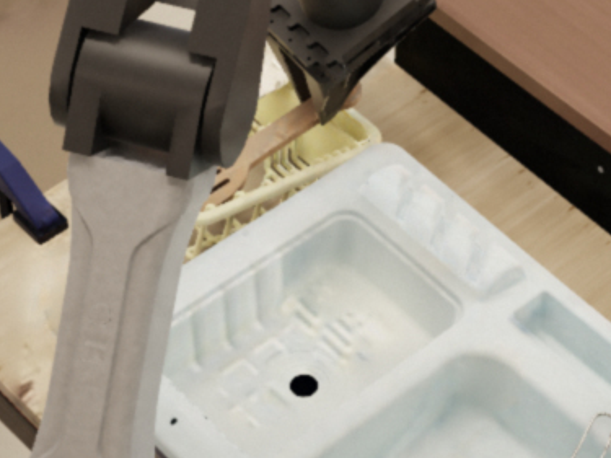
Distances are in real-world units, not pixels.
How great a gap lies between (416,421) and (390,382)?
0.122ft

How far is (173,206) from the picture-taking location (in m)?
1.023

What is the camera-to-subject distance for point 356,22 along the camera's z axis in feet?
4.422

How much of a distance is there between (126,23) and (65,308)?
0.147 meters

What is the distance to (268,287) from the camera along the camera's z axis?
53.08 inches

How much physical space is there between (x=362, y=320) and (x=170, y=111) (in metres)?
0.387

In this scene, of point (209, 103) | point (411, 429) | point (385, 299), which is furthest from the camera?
point (385, 299)

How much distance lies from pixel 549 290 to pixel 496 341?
0.054 m

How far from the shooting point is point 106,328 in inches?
41.10

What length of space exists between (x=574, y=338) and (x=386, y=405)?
13.9cm

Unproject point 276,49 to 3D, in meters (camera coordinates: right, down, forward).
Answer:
(-0.020, -0.121, 1.397)

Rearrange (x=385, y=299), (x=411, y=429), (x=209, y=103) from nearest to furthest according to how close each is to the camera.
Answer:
1. (x=209, y=103)
2. (x=411, y=429)
3. (x=385, y=299)

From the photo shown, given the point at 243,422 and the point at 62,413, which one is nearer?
the point at 62,413

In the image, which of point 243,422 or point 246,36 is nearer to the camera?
point 246,36

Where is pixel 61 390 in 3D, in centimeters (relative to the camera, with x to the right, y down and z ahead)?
(-12.3, 8.1, 105.9)

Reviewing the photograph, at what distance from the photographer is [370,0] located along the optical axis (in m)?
1.339

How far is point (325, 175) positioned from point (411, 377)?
210 mm

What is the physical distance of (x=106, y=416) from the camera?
1.056 metres

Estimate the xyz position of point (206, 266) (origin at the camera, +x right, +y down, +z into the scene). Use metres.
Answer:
(-0.063, 0.024, 1.325)

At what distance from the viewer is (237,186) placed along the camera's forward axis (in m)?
1.408

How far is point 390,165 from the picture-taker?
138.1 centimetres

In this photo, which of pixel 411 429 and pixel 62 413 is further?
pixel 411 429

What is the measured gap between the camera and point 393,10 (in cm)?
135.3
